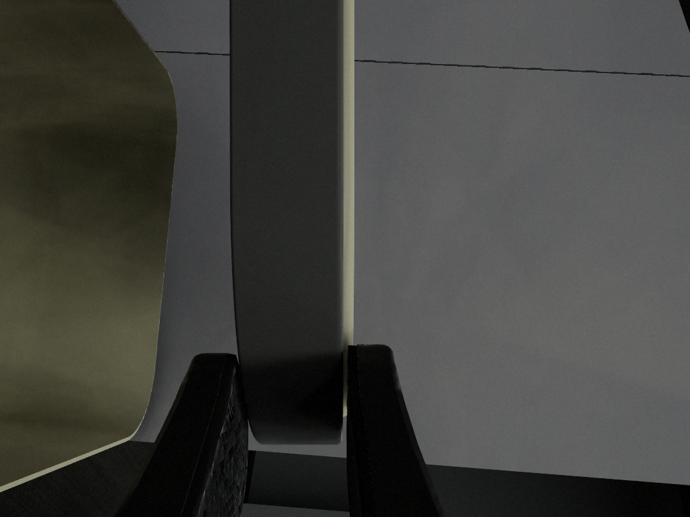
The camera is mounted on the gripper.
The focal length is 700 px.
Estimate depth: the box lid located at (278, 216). Maybe 92 millimetres.
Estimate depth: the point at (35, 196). Maybe 485 millimetres.
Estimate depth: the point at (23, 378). Maybe 468 millimetres.
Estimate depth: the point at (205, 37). Maybe 711 millimetres.
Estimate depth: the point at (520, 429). Maybe 462 millimetres.
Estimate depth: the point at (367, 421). Maybe 87 millimetres.
